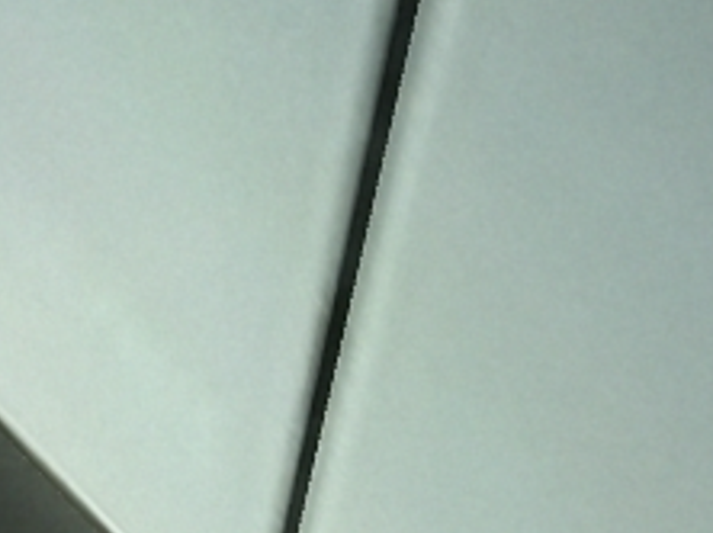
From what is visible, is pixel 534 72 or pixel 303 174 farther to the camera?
pixel 303 174

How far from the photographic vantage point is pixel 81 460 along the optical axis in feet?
2.07

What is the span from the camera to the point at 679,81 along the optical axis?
0.36 meters

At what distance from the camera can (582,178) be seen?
0.39 meters

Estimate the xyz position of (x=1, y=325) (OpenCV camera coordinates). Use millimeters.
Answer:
(-85, 14, 618)

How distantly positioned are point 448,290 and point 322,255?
1.36 inches

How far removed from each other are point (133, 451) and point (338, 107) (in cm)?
18.5

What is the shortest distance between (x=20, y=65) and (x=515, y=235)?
14.5 cm

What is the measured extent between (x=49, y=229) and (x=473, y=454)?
132mm

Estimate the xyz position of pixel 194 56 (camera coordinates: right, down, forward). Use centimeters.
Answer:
(-2.9, -3.7, 46.4)

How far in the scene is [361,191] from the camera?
44.8 cm

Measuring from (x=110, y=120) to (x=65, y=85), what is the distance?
0.044ft

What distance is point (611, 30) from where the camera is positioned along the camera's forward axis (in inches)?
14.41

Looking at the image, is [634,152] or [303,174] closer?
[634,152]

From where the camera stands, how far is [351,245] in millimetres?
464

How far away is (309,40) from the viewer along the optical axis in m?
0.43

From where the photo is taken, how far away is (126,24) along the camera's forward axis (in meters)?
0.48

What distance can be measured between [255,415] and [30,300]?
0.273 ft

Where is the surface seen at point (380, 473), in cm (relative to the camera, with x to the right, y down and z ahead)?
(0.5, 4.0, 50.7)

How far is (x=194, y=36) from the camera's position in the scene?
0.46m
